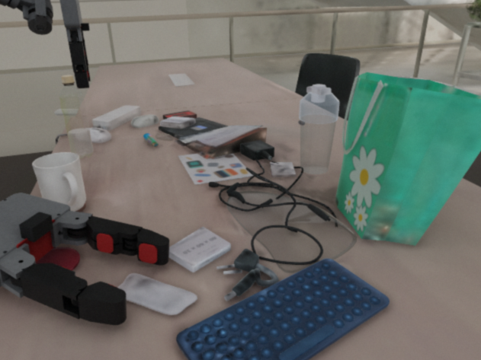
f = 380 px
How far does the clear bottle at 78,125 extend at its longest? -> close to 7.9 inches
Which object has the greater depth, the clear shaker bottle at 310,135 or the clear bottle at 78,125? -> Farther: the clear bottle
What gripper opening do I need for the clear shaker bottle at 310,135? -> My estimate is 2.9 inches.
1 inch: is the clear bottle at 78,125 wider than that? -> yes
